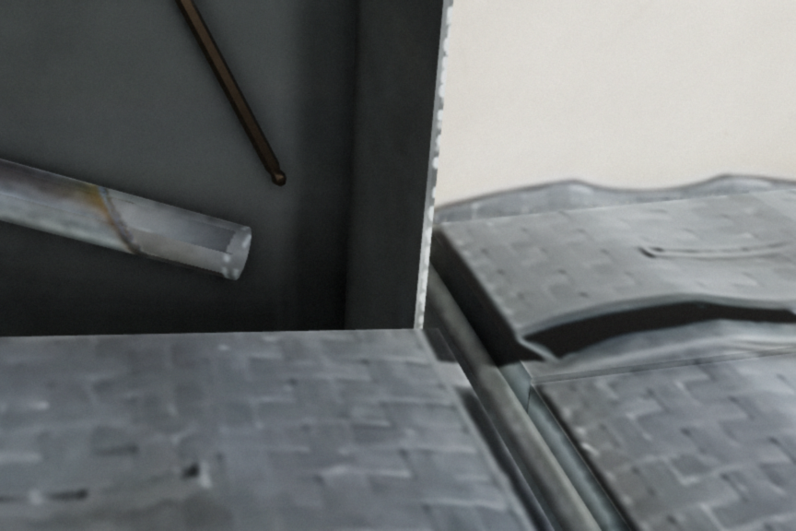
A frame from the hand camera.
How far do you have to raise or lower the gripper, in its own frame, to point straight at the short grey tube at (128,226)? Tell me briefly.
Go 5.9 in down.
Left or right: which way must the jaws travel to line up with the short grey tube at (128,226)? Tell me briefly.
From what I can see, left.
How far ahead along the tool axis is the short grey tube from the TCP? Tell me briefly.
Close to 16.1 in.
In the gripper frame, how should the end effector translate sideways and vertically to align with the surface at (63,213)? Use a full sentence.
Move the gripper 5.4 in to the left and 5.5 in down.
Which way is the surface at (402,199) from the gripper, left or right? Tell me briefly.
Pretty sure it's right.
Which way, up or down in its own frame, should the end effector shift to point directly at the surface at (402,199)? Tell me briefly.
It's down in the gripper's frame.
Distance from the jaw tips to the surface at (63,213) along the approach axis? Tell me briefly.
15.9 in ahead.
